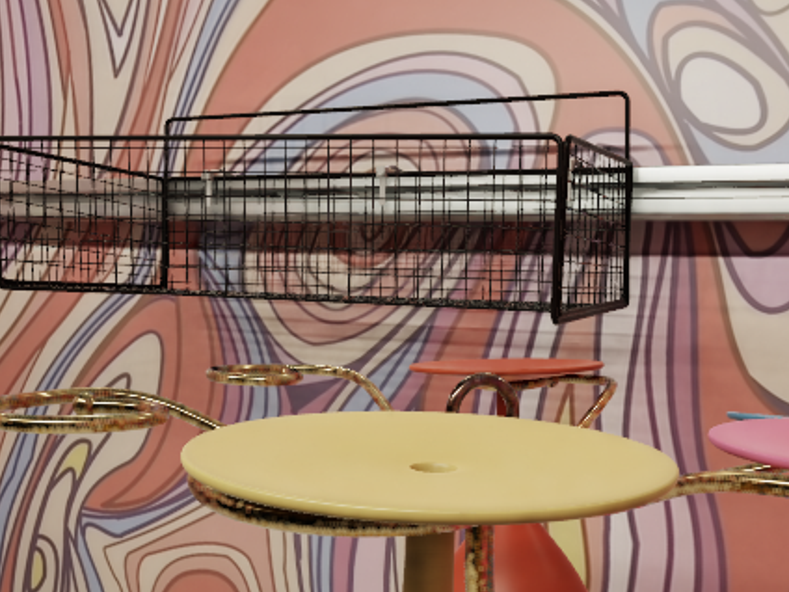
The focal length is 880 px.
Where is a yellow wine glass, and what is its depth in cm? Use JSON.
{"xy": [404, 466], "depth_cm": 13.8}
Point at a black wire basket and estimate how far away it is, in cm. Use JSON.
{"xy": [555, 309], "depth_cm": 39.9}
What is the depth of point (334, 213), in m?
0.61
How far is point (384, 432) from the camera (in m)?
0.16
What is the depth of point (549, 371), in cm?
30.7
